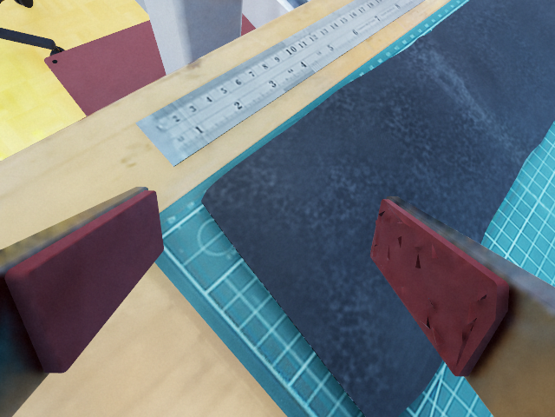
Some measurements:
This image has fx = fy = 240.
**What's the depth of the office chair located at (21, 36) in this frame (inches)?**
around 33.5in

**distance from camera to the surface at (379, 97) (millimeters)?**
around 144mm

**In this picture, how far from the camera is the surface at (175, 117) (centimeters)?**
around 12.0cm

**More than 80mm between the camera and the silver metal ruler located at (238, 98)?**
yes

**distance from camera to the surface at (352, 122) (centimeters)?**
around 13.5cm

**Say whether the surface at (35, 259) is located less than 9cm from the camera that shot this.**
yes

